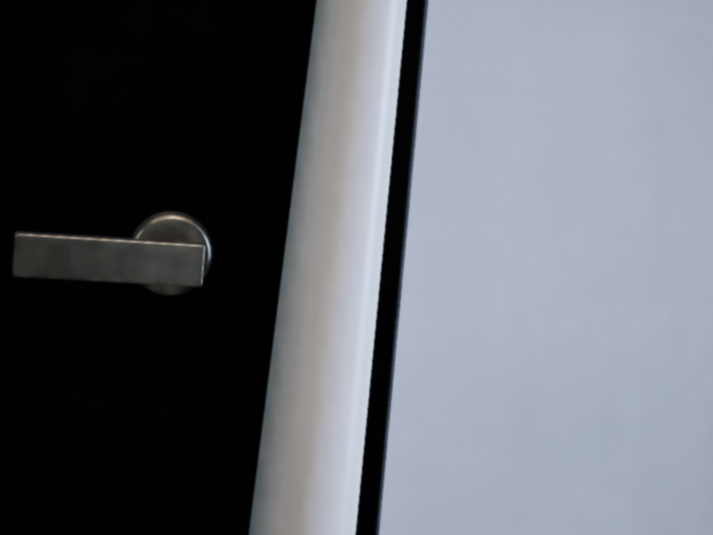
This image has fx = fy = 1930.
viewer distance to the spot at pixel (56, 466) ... 1100 millimetres
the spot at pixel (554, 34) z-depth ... 974 millimetres
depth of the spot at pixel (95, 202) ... 1082 millimetres
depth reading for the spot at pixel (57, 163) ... 1074 millimetres
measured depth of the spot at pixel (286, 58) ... 1091 millimetres
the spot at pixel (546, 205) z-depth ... 986 millimetres
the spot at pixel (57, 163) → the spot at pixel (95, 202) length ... 30 millimetres
